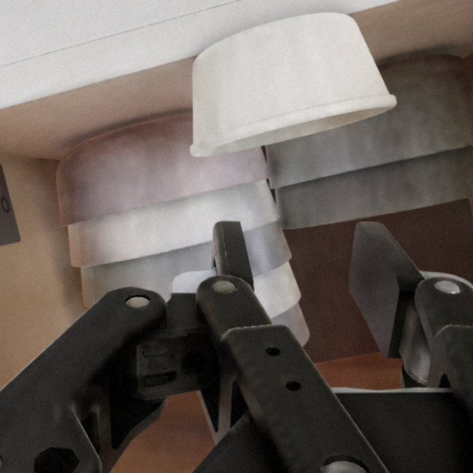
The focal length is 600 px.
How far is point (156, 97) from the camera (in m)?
0.35
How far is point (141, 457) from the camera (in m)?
0.47
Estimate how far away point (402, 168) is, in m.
0.40
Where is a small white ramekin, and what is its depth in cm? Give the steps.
Pixel: (261, 88)
Edge pixels: (193, 102), (372, 57)
Size in the image = √((372 − 193)² + (102 − 57)²) = 185 px
Physical size ≈ 7.7 cm
Depth = focal length × physical size ÷ size in the image = 600 × 7.7 ÷ 185 = 25.0 cm
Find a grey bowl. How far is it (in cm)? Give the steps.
Pixel: (393, 177)
Edge pixels: (387, 163), (397, 212)
Size in the image = √((397 − 387)² + (212 − 163)²) = 50 px
Physical size ≈ 3.3 cm
Depth = focal length × physical size ÷ size in the image = 600 × 3.3 ÷ 50 = 39.6 cm
